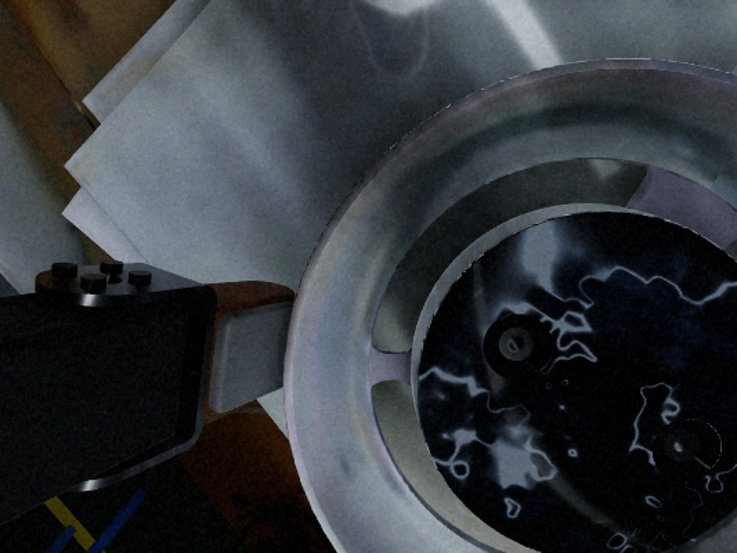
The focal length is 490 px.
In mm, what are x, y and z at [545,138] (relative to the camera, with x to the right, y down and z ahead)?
(44, -34, 118)

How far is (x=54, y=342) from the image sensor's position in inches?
2.90

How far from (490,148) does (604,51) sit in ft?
0.135

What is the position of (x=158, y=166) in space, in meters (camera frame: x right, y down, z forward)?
(-0.069, -0.036, 0.166)

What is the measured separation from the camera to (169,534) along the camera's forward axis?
132.2 cm

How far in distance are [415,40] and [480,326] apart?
8.2 centimetres

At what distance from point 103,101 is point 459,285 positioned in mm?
136

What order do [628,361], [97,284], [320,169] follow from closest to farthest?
[97,284] < [628,361] < [320,169]

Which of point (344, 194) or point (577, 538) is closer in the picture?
point (577, 538)

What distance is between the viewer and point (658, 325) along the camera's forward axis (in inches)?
4.08

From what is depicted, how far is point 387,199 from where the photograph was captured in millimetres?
121

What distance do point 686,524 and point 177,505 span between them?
55.14 inches

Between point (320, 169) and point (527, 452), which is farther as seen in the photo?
point (320, 169)

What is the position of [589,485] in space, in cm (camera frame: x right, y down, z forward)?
(5.1, 4.8, 11.0)

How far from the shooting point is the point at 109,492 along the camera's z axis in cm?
132.8

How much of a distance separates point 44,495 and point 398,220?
0.089m

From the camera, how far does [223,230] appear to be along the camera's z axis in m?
0.168

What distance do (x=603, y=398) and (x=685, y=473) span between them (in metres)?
0.026

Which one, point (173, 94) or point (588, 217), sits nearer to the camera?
point (588, 217)

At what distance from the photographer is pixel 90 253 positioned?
264 mm

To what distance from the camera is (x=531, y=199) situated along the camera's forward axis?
0.141 m

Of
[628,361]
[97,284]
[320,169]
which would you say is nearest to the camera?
[97,284]

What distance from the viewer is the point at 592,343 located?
0.106 metres
